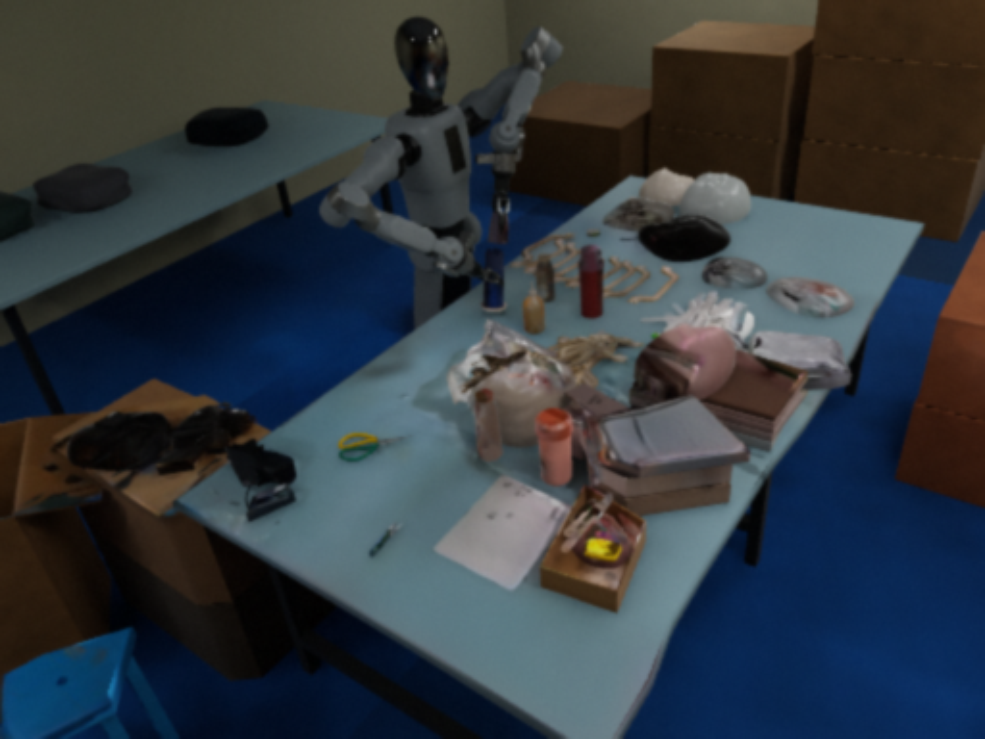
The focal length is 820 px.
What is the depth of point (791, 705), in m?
2.288
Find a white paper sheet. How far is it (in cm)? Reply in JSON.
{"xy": [503, 512], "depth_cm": 196.2}
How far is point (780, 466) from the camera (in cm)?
309.9
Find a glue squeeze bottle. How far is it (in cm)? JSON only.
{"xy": [533, 324], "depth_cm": 259.8}
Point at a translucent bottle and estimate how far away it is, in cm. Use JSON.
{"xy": [543, 280], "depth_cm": 274.5}
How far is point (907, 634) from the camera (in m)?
2.446
